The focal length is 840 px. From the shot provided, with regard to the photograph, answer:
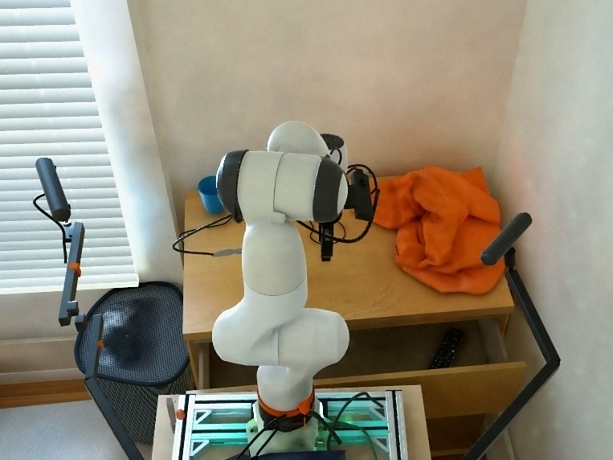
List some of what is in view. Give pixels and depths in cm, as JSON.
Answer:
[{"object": "black remote control", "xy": [447, 341], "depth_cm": 221.1}]

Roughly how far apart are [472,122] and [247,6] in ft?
2.313

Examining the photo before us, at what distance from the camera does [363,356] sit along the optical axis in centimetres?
221.9

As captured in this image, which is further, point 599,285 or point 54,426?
point 54,426

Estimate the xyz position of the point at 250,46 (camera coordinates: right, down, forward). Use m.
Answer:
(-0.137, -0.449, 2.060)

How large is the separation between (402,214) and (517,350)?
1.661 feet

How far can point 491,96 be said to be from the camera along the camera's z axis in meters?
2.226

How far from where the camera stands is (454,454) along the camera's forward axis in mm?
2633

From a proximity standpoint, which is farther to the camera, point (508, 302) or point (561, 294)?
point (508, 302)

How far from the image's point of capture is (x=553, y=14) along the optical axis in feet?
6.020

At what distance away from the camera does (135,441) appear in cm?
268.6

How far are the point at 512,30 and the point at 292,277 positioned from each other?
1.044 m

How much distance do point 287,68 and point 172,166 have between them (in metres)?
0.449

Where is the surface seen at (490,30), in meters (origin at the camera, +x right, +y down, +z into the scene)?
(0.455, -0.493, 2.072)

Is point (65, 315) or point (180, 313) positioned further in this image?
point (180, 313)

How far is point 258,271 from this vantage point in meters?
1.370

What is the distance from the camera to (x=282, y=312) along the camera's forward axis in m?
1.438

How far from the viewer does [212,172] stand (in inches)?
92.78
